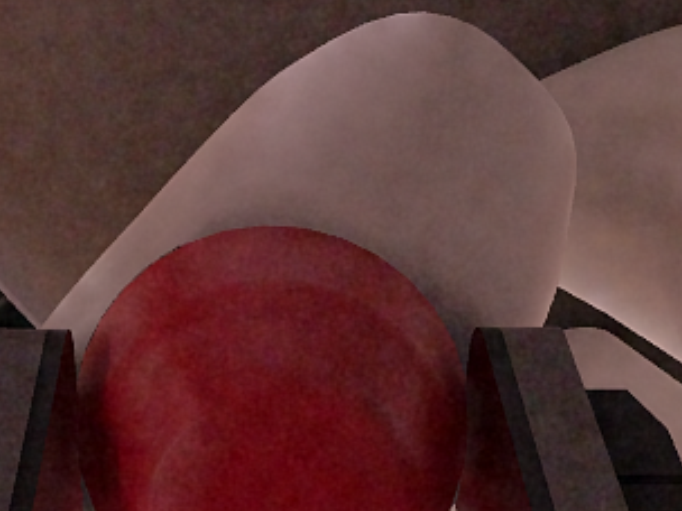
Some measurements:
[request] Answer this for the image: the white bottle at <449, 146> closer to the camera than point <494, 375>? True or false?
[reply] false
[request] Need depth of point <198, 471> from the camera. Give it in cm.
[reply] approximately 9.5 centimetres
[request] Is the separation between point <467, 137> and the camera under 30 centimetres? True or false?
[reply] true
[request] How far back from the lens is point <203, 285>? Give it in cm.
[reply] approximately 10.9 centimetres
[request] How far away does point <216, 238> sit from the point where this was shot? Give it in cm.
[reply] approximately 11.9 centimetres
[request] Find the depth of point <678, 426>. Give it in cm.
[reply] approximately 27.3 centimetres
